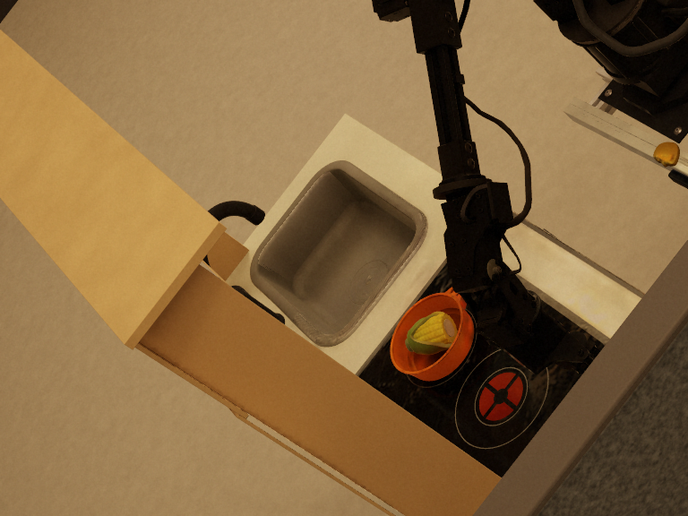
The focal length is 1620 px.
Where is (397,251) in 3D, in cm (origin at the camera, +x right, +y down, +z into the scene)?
(6.1, -0.8, 186.4)

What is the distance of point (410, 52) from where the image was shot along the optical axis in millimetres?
3191

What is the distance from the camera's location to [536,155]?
277.4 centimetres

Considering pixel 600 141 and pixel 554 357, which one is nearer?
pixel 554 357

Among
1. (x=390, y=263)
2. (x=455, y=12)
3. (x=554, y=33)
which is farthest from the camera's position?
(x=554, y=33)

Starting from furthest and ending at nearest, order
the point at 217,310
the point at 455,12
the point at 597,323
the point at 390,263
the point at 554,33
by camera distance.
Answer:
the point at 554,33
the point at 390,263
the point at 597,323
the point at 455,12
the point at 217,310

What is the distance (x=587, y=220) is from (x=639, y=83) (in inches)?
38.89

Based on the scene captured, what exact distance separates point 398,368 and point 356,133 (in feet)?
1.354

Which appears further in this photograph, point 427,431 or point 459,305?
point 459,305

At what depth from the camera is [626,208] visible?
8.397 feet

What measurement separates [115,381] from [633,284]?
1246 mm

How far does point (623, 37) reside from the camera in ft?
5.162

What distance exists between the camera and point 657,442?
1.170 m

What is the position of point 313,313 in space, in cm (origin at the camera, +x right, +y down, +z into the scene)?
(-3.5, 6.4, 188.4)

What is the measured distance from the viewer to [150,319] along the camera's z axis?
3.912ft

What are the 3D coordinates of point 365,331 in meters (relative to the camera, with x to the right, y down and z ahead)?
(0.023, 0.077, 1.722)

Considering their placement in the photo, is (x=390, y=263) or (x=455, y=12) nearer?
(x=455, y=12)

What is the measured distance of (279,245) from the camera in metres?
1.932

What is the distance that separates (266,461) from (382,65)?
2.838 feet

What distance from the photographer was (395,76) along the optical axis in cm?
318.3

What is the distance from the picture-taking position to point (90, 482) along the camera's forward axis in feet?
10.396

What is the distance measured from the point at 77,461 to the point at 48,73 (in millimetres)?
1827

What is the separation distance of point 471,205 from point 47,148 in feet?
1.282
